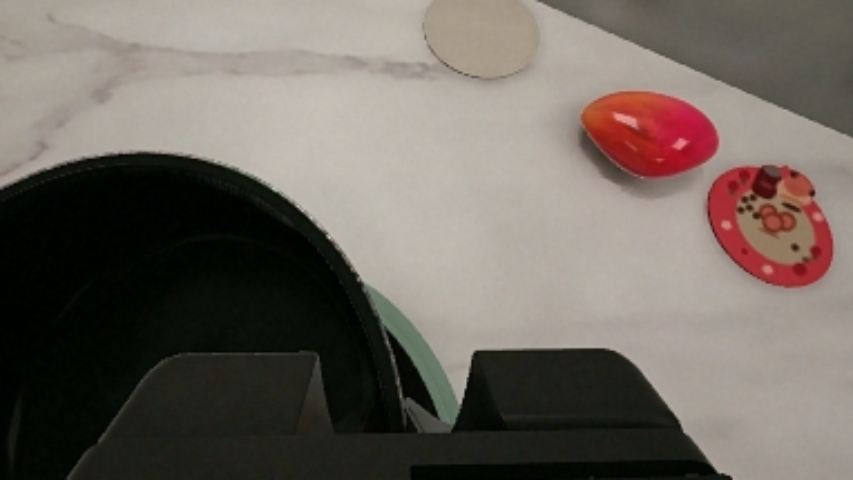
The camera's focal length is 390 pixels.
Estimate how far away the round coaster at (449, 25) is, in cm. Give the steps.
Actual span ≈ 12.0 cm
Edge pixels: (424, 31), (537, 31)
Apparent span = 537 - 424 = 113 px
Distance from the camera = focal length × actual span / apparent span = 390 × 12.0 / 113 = 41.4 cm
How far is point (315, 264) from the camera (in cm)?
19.6
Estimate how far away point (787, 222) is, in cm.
34.5
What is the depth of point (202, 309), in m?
0.20
